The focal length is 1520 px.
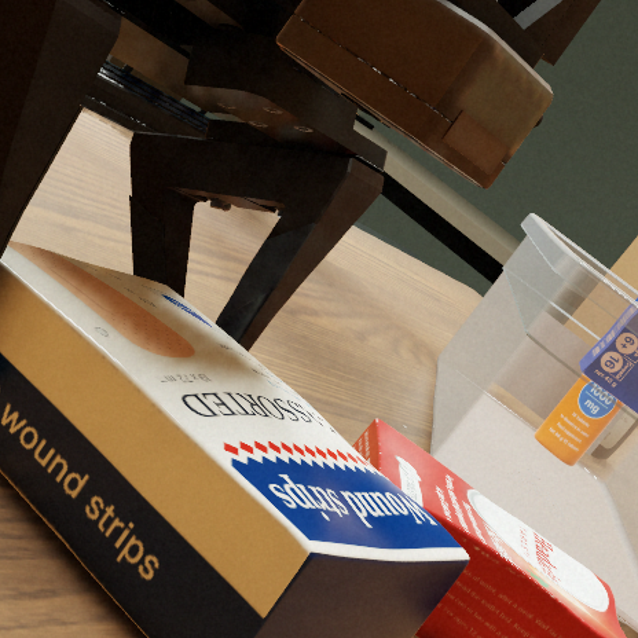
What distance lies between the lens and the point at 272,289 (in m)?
0.38

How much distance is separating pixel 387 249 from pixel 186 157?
86.6cm

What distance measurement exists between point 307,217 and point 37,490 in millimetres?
115

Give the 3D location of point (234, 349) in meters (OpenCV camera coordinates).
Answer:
(-0.019, 0.007, 0.336)

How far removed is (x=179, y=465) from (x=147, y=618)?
2.9 cm

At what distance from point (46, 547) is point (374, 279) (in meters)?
0.74

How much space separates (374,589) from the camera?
29.6cm

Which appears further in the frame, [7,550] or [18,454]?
[18,454]

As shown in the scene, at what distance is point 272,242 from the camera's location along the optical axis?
38.0 cm

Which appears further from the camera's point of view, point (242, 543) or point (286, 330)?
point (286, 330)

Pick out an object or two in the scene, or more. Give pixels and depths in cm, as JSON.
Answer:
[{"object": "plaster box", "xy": [233, 539], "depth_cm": 27.0}]

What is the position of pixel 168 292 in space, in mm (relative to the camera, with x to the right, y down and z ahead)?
(-37, -7, 369)

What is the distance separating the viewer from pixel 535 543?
440 mm

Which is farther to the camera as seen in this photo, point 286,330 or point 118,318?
point 286,330

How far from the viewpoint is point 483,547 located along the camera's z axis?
1.268 ft

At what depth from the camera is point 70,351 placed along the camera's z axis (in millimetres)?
293

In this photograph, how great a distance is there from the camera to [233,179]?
390 millimetres

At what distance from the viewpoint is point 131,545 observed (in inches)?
11.04
